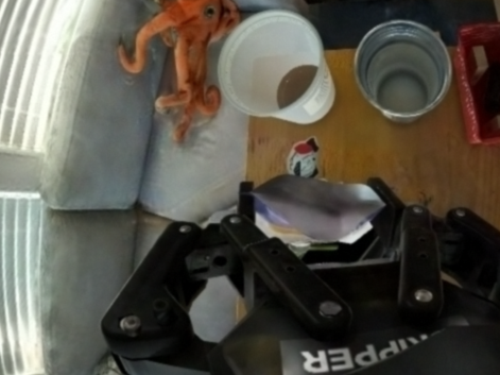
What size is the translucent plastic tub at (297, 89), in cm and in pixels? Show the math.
True size ≈ 12.3 cm
Edge pixels: (220, 54), (329, 72)
Size in pixels = sqrt((329 - 220)^2 + (72 - 54)^2) = 110 px
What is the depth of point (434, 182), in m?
0.363
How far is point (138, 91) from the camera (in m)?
1.162
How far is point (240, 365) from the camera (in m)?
0.060
